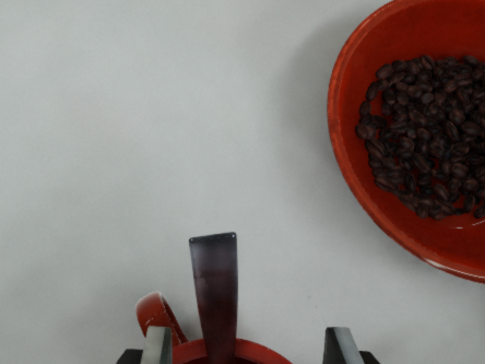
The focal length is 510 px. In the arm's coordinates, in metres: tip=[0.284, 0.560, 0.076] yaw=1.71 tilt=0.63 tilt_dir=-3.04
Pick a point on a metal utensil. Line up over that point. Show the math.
Metal utensil: at (209, 258)
Spot straight below the gripper: (228, 325)
Gap right in the image ≈ -0.013 m
Gap up in the image ≈ 0.025 m
Image right, in the arm's axes = (cos(yaw), sin(yaw)) = (cos(1.71), sin(1.71)) = (-0.139, 0.990)
Image up, in the arm's axes = (-sin(yaw), cos(yaw)) = (-0.990, -0.139)
Move = gap right × image right + gap up × image up = -0.013 × (-0.139, 0.990) + 0.025 × (-0.990, -0.139) = (-0.023, -0.016) m
Target = tip + move = (0.284, 0.560) + (-0.023, -0.016) = (0.261, 0.544) m
Distance to move = √((-0.023)² + (-0.016)²) = 0.028 m
Lined up before the move (within 0.02 m)? 0.028 ≥ 0.02, so no
